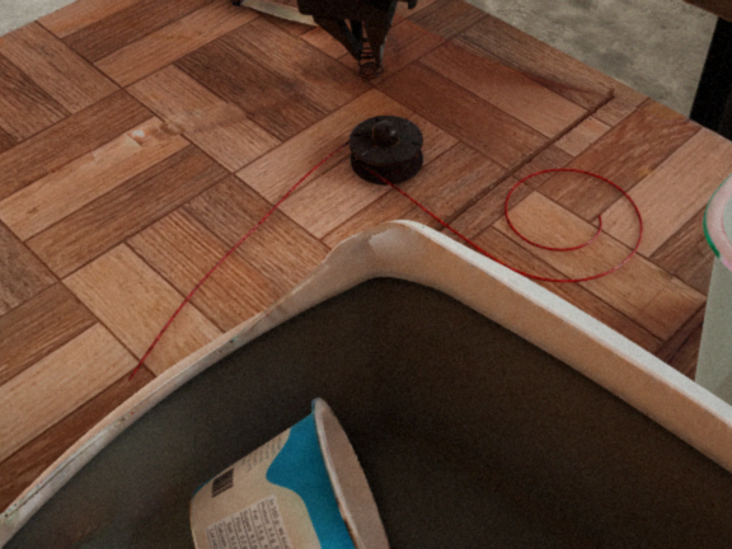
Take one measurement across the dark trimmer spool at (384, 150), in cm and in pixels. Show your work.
Physical size: about 5.3 cm
Endpoints: (350, 150), (421, 150)
Size in the image = 421 - 350 = 71 px
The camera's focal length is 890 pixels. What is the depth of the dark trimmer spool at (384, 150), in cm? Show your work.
Distance from the camera = focal length * physical size / size in the image = 890 * 5.3 / 71 = 66.4 cm
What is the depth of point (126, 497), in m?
0.43
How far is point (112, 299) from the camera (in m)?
0.60
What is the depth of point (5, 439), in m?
0.53
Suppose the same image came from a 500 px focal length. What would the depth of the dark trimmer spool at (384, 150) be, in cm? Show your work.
Distance from the camera = focal length * physical size / size in the image = 500 * 5.3 / 71 = 37.3 cm
